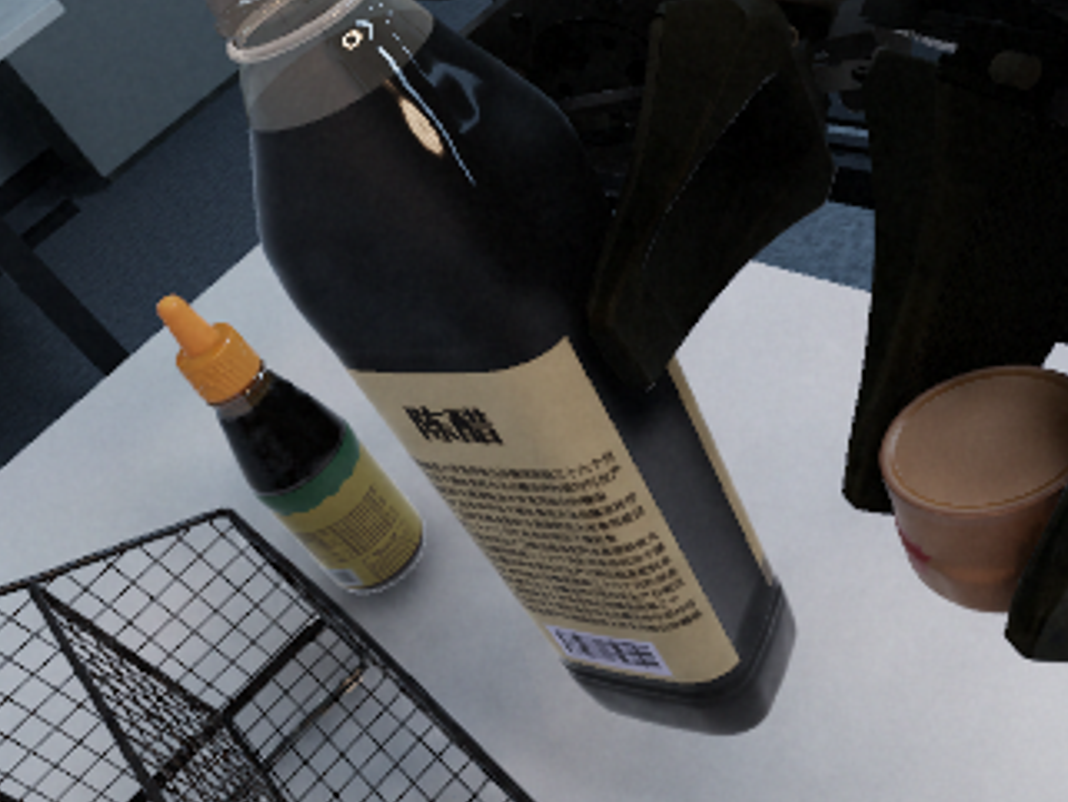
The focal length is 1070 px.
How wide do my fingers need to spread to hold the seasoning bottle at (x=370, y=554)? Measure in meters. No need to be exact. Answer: 0.05 m
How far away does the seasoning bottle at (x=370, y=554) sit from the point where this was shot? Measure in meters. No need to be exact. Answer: 0.53 m
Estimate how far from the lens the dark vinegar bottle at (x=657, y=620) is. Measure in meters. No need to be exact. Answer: 0.26 m
